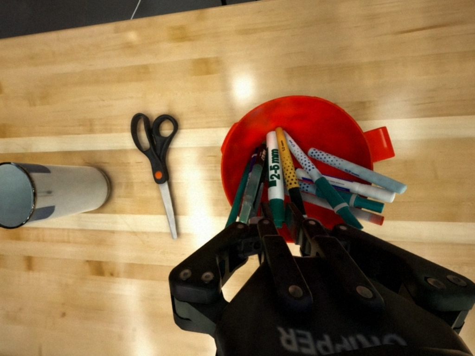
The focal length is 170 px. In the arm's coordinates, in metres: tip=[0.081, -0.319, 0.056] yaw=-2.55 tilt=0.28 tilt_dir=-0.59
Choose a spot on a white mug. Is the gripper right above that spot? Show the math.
White mug: pixel (19, 182)
Going straight down, the gripper lands at: (275, 208)
Error right in the image ≈ -0.320 m
Error up in the image ≈ 0.024 m
Image right, in the arm's axes = (cos(yaw), sin(yaw)) = (cos(-2.55), sin(-2.55)) = (-0.830, -0.558)
Image up, in the arm's axes = (-sin(yaw), cos(yaw)) = (0.558, -0.830)
Move = error right × image right + error up × image up = -0.320 × (-0.830, -0.558) + 0.024 × (0.558, -0.830) = (0.279, 0.159) m
New position = tip + move = (0.081, -0.319) + (0.279, 0.159) = (0.360, -0.160) m
Distance to move = √(0.279² + 0.159²) = 0.321 m
Lined up (within 0.02 m)? 0.321 ≥ 0.02, so no
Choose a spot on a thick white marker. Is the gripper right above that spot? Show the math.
Thick white marker: pixel (274, 180)
Going straight down, the gripper lands at: (275, 208)
Error right in the image ≈ 0.001 m
Error up in the image ≈ 0.030 m
Image right, in the arm's axes = (cos(yaw), sin(yaw)) = (cos(-2.55), sin(-2.55)) = (-0.830, -0.558)
Image up, in the arm's axes = (-sin(yaw), cos(yaw)) = (0.558, -0.830)
Move = error right × image right + error up × image up = 0.001 × (-0.830, -0.558) + 0.030 × (0.558, -0.830) = (0.016, -0.025) m
New position = tip + move = (0.081, -0.319) + (0.016, -0.025) = (0.097, -0.344) m
Distance to move = √(0.016² + (-0.025)²) = 0.030 m
Lined up (within 0.02 m)? 0.030 ≥ 0.02, so no
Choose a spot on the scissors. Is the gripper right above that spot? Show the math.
Scissors: pixel (158, 168)
Going straight down, the gripper lands at: (275, 208)
Error right in the image ≈ -0.164 m
Error up in the image ≈ 0.045 m
Image right, in the arm's axes = (cos(yaw), sin(yaw)) = (cos(-2.55), sin(-2.55)) = (-0.830, -0.558)
Image up, in the arm's axes = (-sin(yaw), cos(yaw)) = (0.558, -0.830)
Move = error right × image right + error up × image up = -0.164 × (-0.830, -0.558) + 0.045 × (0.558, -0.830) = (0.161, 0.054) m
New position = tip + move = (0.081, -0.319) + (0.161, 0.054) = (0.242, -0.265) m
Distance to move = √(0.161² + 0.054²) = 0.170 m
Lined up (within 0.02 m)? 0.170 ≥ 0.02, so no
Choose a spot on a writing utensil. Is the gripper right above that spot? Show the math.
Writing utensil: pixel (260, 156)
Going straight down, the gripper lands at: (275, 208)
Error right in the image ≈ -0.015 m
Error up in the image ≈ 0.056 m
Image right, in the arm's axes = (cos(yaw), sin(yaw)) = (cos(-2.55), sin(-2.55)) = (-0.830, -0.558)
Image up, in the arm's axes = (-sin(yaw), cos(yaw)) = (0.558, -0.830)
Move = error right × image right + error up × image up = -0.015 × (-0.830, -0.558) + 0.056 × (0.558, -0.830) = (0.044, -0.038) m
New position = tip + move = (0.081, -0.319) + (0.044, -0.038) = (0.125, -0.357) m
Distance to move = √(0.044² + (-0.038)²) = 0.058 m
Lined up (within 0.02 m)? 0.058 ≥ 0.02, so no
